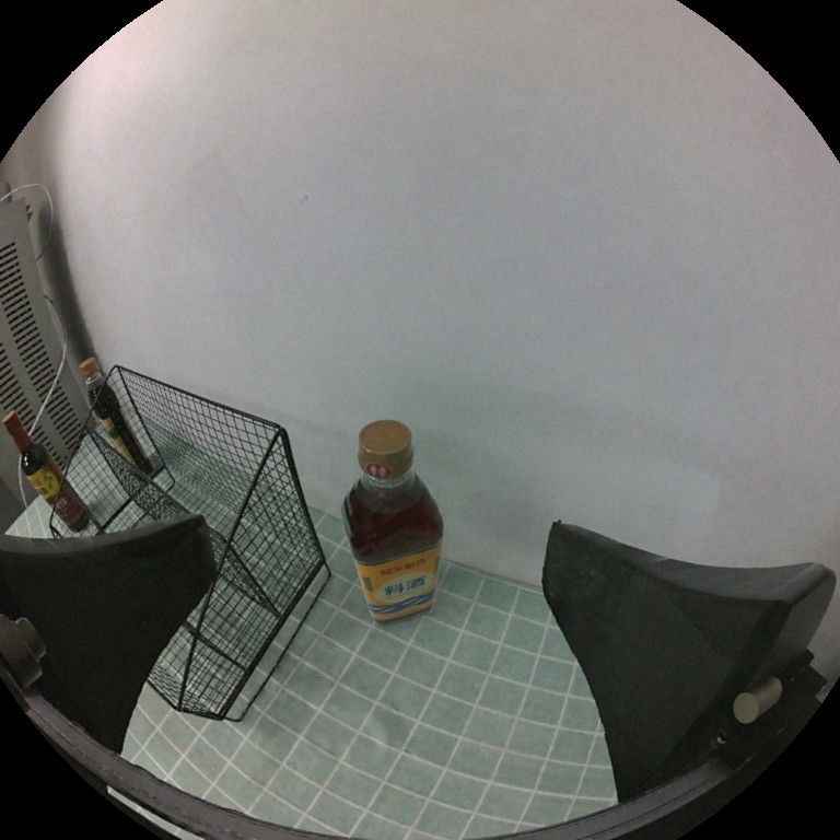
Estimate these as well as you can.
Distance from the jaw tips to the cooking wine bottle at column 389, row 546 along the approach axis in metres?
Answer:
0.130 m
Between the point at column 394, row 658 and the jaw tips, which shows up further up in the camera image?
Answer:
the jaw tips
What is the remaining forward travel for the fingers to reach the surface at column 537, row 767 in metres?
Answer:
0.068 m
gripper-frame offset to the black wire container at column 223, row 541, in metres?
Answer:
0.127 m to the left, 0.064 m down, 0.111 m forward
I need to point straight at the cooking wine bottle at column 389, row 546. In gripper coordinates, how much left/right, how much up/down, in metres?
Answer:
0.007 m to the left, 0.066 m down
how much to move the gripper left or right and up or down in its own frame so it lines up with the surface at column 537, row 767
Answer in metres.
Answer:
0.131 m to the right, 0.318 m down
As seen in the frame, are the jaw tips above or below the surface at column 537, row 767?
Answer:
above
